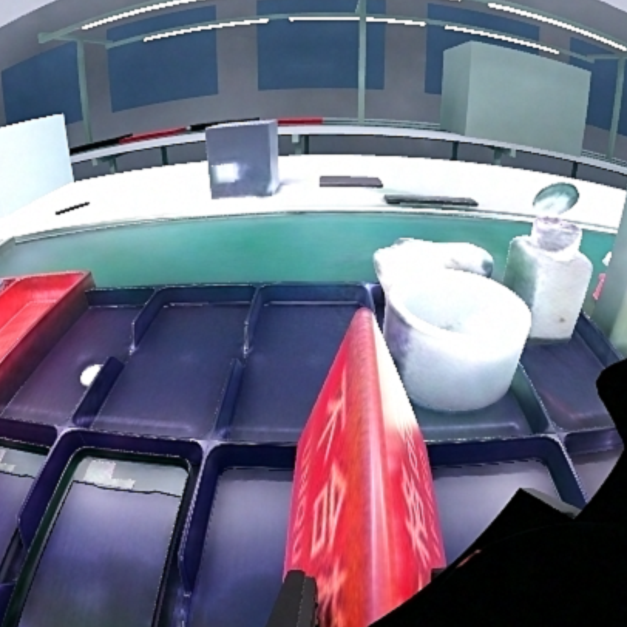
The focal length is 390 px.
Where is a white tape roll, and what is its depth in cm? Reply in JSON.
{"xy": [457, 351], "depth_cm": 20.1}
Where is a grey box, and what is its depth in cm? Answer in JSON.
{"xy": [237, 170], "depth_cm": 60.4}
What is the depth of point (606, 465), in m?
0.185
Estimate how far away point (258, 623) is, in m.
0.127
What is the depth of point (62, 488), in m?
0.166
